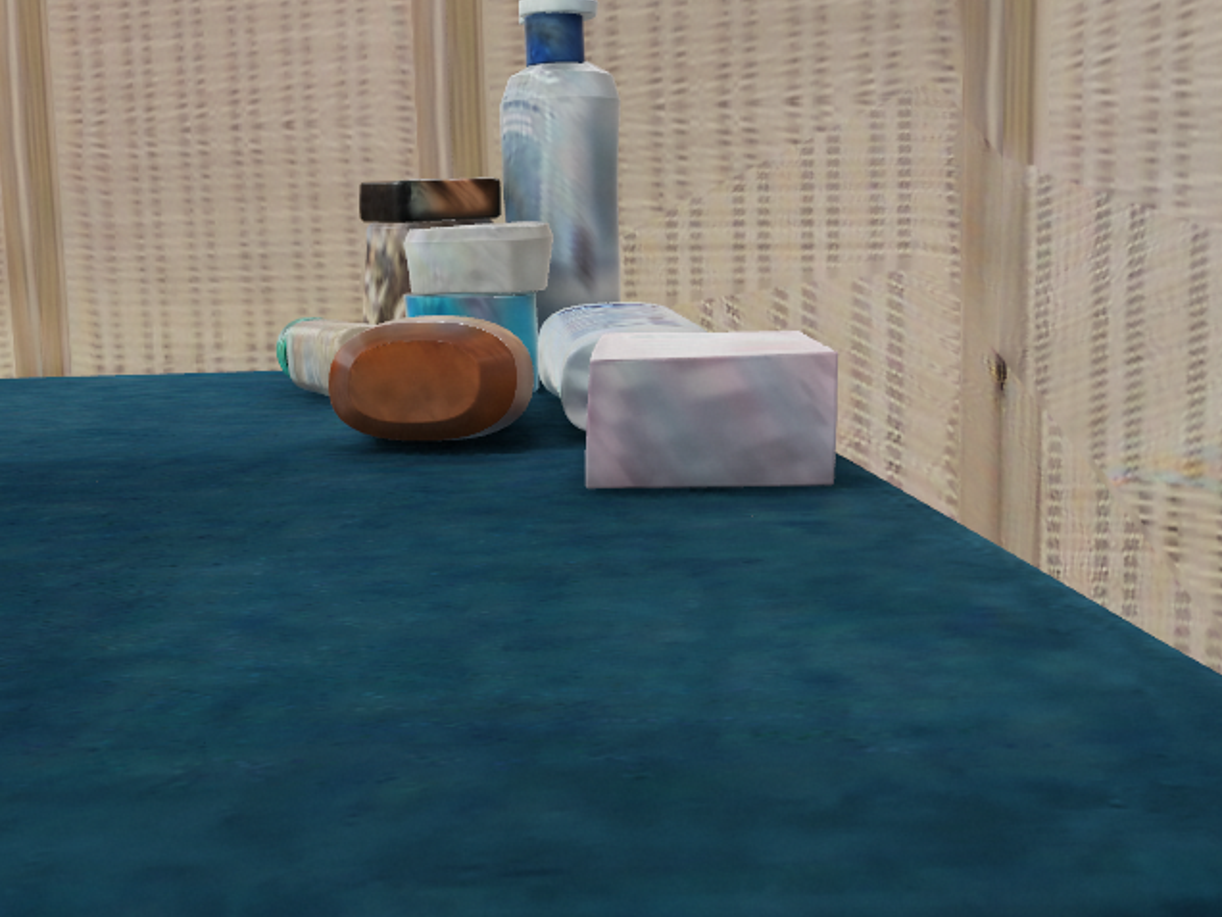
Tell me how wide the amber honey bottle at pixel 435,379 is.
4 cm
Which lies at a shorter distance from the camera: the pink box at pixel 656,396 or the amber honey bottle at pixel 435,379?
the pink box
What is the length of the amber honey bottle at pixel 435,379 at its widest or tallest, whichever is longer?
7 cm
